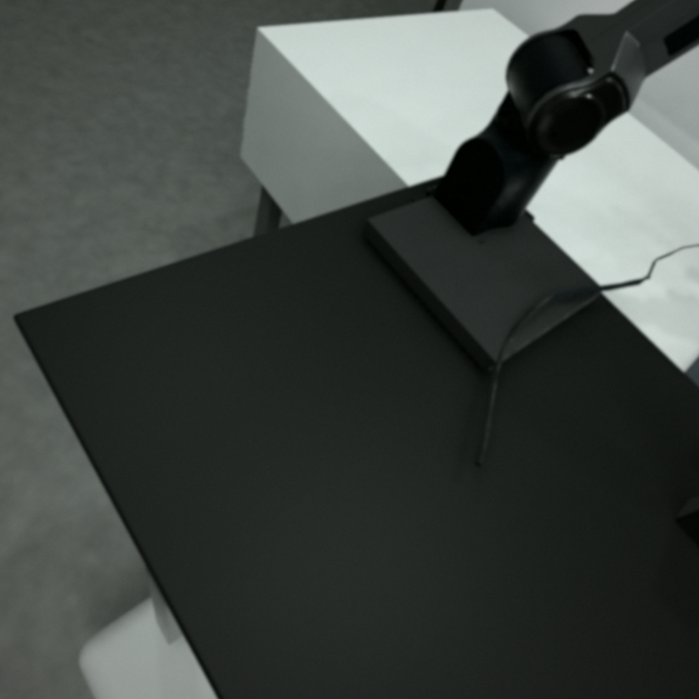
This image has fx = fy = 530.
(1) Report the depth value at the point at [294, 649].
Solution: about 29.2 cm
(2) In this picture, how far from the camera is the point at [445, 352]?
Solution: about 43.7 cm
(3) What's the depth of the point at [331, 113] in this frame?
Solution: about 80.8 cm
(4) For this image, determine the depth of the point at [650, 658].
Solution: about 34.3 cm
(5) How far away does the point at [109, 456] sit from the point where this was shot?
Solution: about 32.1 cm
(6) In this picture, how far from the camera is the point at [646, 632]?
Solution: about 35.2 cm
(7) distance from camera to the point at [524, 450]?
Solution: about 40.5 cm
